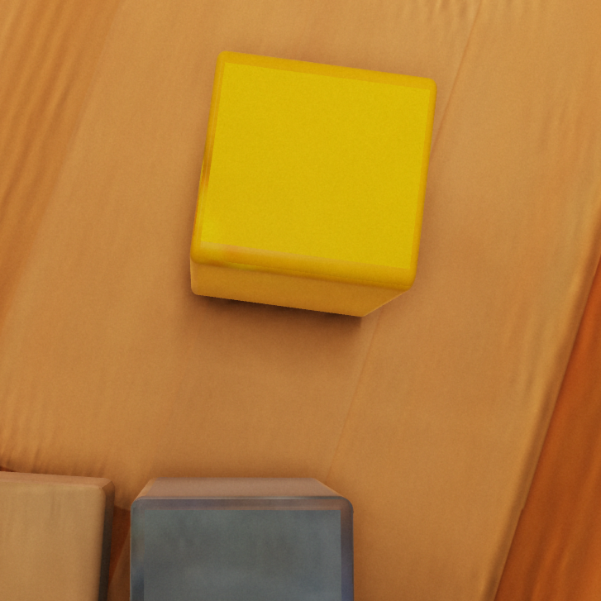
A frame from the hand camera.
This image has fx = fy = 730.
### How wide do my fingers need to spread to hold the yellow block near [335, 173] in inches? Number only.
1.2

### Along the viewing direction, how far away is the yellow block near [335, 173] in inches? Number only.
3.8

